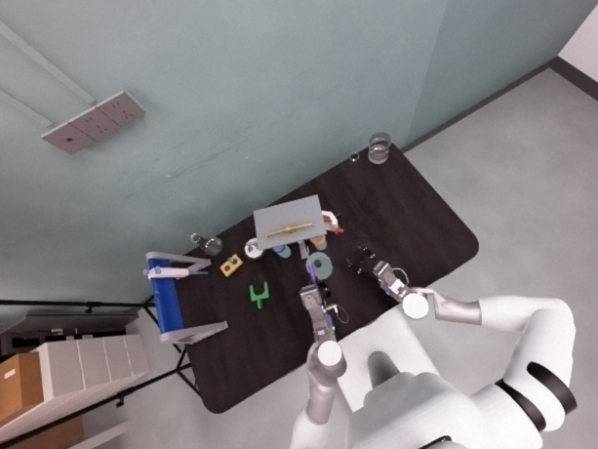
what is distance of the point at <145, 224> to the camera
Measure in inches. 49 inches, roughly.
Please estimate how far the clear conical flask at <216, 246> lies from the large clear beaker at <381, 148>. Measure in inches. Looks like 32 inches.
How far back from the lens is the point at <231, 428> (inches)? 61 inches from the camera.
how much further back is the clear conical flask at <216, 246> compared to the grey stand at <274, 221>
Measure in inches. Looks like 9 inches.
Depth of the large clear beaker at <381, 148> from the viewer (inches)? Looks like 41 inches.
How far does the point at <433, 411> lie from the point of view of this shot (inches)? Somewhere near 16 inches.
